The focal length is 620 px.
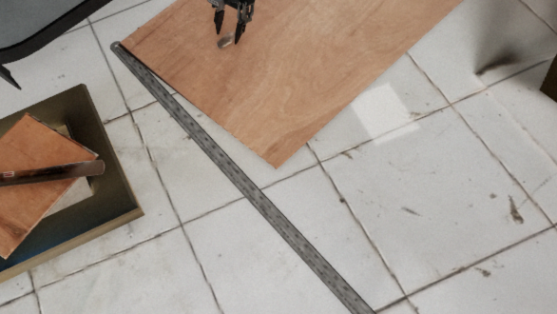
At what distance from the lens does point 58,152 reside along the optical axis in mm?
1187

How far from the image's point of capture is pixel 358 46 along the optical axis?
4.598 ft

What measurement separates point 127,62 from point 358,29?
535mm

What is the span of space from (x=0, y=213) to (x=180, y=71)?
498 millimetres

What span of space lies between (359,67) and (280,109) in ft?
0.67

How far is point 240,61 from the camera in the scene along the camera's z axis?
1.39 m

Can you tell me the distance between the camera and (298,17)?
1.45 metres

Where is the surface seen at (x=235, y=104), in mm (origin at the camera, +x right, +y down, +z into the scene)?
(-93, -114, 1325)

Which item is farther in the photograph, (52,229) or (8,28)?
(8,28)

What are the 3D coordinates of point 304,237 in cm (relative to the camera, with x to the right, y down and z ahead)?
(4.7, 14.9, 116.8)

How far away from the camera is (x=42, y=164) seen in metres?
1.17

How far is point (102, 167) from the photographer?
1.14m

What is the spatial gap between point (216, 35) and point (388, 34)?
0.39 metres

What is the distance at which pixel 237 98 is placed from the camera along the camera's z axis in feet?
4.37

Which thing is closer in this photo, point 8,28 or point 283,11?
point 8,28

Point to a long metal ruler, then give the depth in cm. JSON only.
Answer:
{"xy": [345, 296], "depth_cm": 111.0}

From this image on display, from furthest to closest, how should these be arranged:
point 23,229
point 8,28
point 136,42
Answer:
point 136,42 > point 8,28 > point 23,229

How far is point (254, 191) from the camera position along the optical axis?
121.9cm
